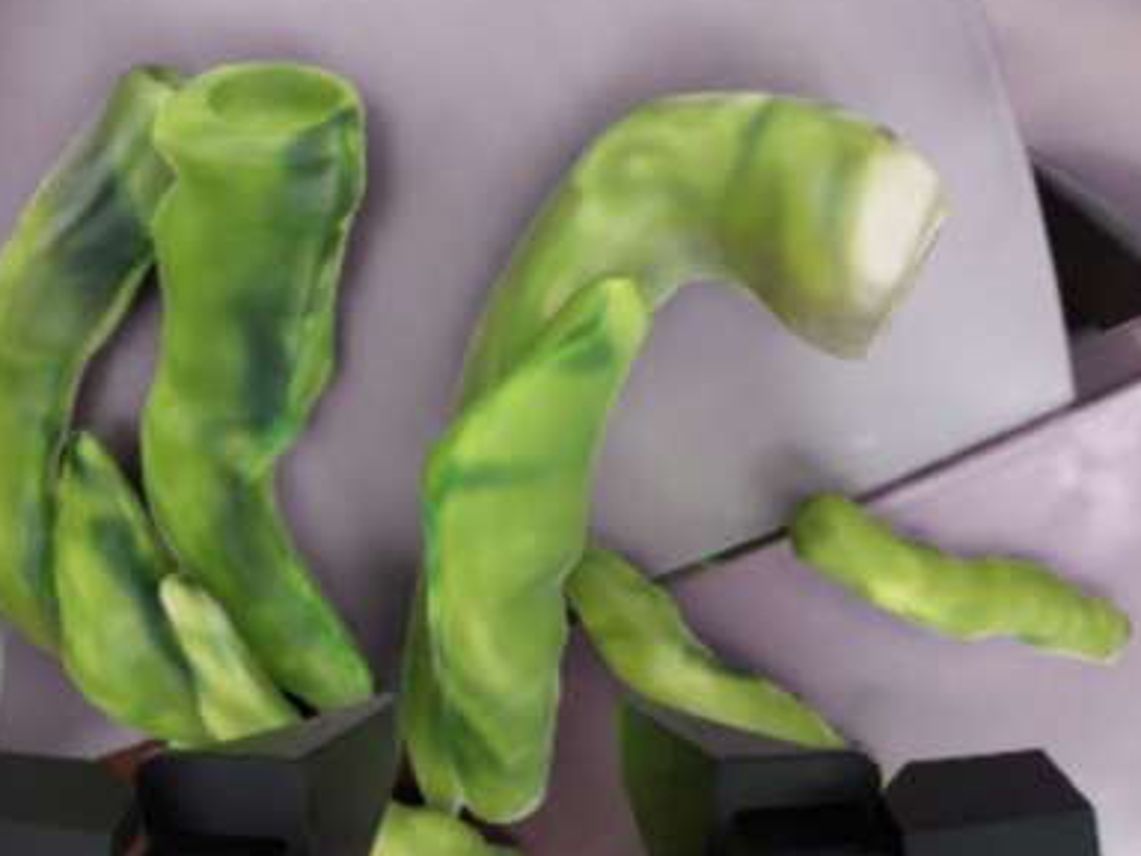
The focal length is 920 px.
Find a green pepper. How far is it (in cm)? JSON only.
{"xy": [500, 453], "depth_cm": 17.3}
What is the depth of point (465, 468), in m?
0.177
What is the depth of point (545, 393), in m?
0.165
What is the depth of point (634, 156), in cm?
17.9
